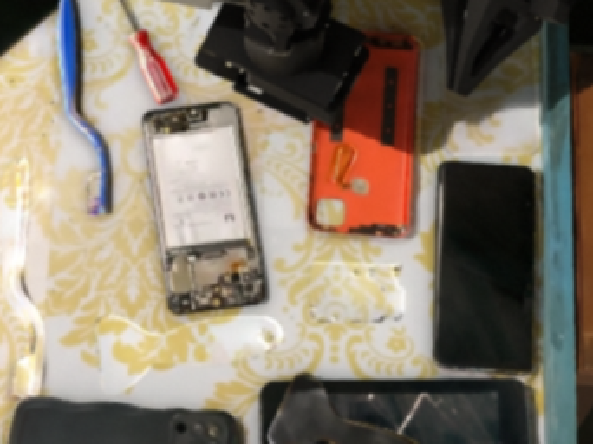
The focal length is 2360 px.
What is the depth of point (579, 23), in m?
2.536
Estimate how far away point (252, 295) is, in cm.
179.4
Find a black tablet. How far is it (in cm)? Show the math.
Location: (427, 401)
Edges: (336, 411), (528, 411)
Size in pixels = 528 − 336 = 192 px
Physical size ≈ 14.2 cm
Depth = focal length × physical size ÷ size in pixels = 2360 × 14.2 ÷ 192 = 174.5 cm
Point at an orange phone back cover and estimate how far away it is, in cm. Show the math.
Location: (375, 139)
Edges: (358, 233), (370, 31)
Size in pixels = √((370 − 358)² + (233 − 31)²) = 202 px
Physical size ≈ 16.6 cm
Depth = focal length × physical size ÷ size in pixels = 2360 × 16.6 ÷ 202 = 193.9 cm
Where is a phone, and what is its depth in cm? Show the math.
Location: (198, 200)
Edges: (154, 214), (251, 200)
Size in pixels = √((251 − 154)² + (214 − 200)²) = 98 px
Physical size ≈ 7.5 cm
Depth = focal length × physical size ÷ size in pixels = 2360 × 7.5 ÷ 98 = 180.6 cm
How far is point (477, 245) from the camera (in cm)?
179.8
